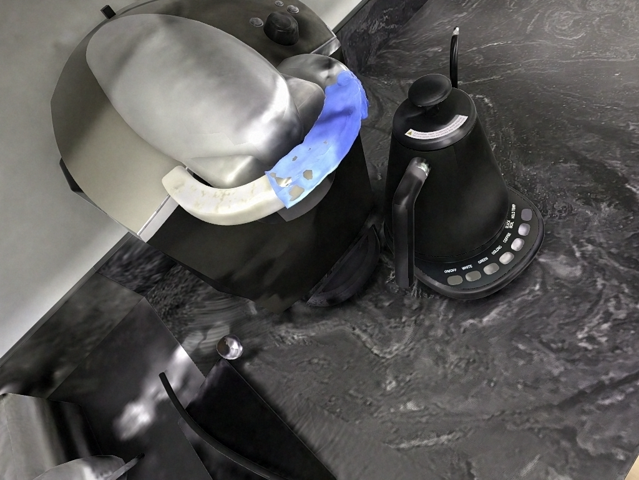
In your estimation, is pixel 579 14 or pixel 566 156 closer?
pixel 566 156

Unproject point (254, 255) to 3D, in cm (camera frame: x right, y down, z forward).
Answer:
(-6.9, 1.6, 39.3)

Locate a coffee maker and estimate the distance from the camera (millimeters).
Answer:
(169,110), 248 millimeters

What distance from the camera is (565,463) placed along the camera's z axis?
1.095ft

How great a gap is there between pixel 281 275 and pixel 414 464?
245 millimetres

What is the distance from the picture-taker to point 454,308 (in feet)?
1.430

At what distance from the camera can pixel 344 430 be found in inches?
16.16

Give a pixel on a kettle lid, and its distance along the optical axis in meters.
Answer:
(438, 115), 0.330 meters

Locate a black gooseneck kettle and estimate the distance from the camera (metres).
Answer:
(425, 222), 0.390 metres

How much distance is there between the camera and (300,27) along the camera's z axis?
12.83 inches

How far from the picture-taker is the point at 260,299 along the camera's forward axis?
458 millimetres

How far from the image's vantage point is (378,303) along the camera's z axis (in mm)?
471

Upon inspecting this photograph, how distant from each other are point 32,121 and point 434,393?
543mm

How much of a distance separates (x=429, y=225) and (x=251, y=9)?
10.45 inches

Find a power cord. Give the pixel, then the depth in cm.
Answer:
(239, 457), 41.8 cm

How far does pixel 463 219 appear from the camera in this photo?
14.89 inches

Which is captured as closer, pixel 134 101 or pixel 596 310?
pixel 134 101

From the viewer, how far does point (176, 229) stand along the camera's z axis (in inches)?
12.21

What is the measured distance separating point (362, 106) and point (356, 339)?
30.5cm

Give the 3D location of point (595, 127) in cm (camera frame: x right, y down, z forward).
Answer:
(36.9, -15.0, 49.0)
